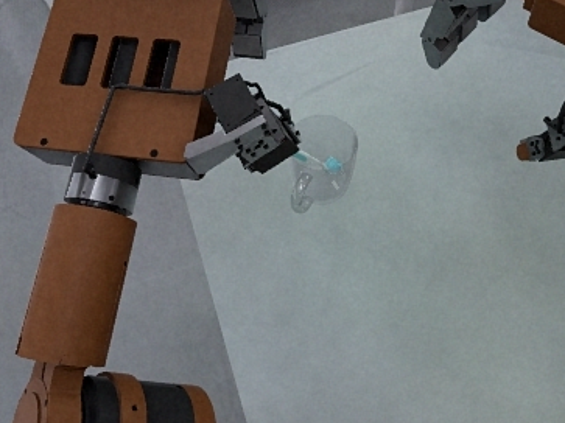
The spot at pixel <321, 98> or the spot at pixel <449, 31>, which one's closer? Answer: spot at pixel <449, 31>
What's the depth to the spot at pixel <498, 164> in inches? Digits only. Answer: 26
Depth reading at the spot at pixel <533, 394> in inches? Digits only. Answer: 21
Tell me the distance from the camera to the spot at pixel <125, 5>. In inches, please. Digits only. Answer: 14
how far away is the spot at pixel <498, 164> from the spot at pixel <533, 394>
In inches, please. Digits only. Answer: 11
